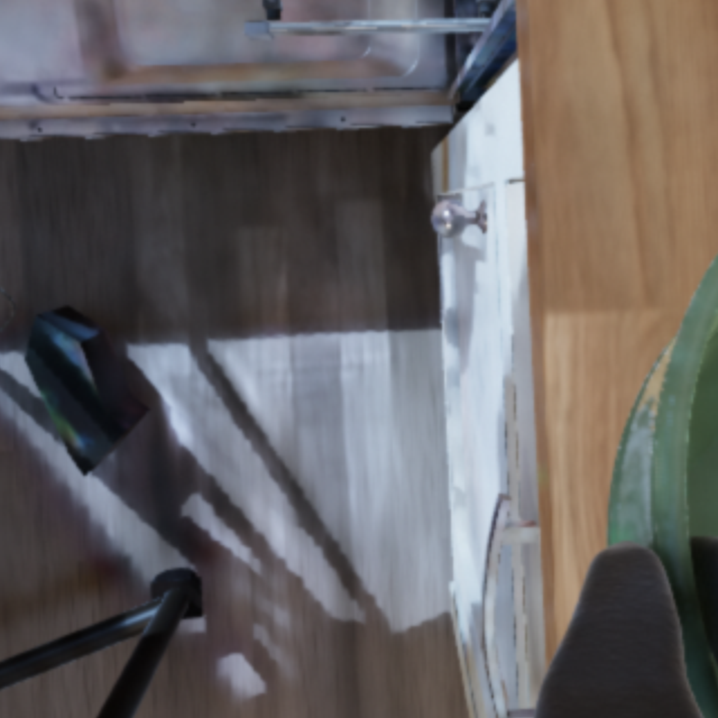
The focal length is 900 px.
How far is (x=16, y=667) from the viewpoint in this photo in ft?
3.915

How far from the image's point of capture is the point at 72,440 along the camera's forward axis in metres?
1.147

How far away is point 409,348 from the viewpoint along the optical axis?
123.3 centimetres

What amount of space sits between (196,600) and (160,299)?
38.1cm

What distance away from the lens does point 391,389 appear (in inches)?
48.94

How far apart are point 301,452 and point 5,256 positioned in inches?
18.27

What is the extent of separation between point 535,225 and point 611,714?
0.775 feet

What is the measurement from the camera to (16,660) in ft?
3.927

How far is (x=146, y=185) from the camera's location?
1205mm

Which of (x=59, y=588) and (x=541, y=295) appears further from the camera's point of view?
(x=59, y=588)

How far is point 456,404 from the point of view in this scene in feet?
3.581

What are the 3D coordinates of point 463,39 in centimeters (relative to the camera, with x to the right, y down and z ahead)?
(11.0, -33.8, 91.2)

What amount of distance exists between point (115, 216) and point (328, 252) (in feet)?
0.926

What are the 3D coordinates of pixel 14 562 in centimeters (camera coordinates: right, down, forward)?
(-44.4, 25.5, 129.3)

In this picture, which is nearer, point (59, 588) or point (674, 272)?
point (674, 272)

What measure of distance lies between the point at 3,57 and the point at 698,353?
0.913 meters

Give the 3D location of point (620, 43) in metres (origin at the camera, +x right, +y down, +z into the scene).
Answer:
(0.091, -0.109, 0.294)

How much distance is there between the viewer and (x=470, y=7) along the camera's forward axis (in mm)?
906

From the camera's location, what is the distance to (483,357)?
0.801 m
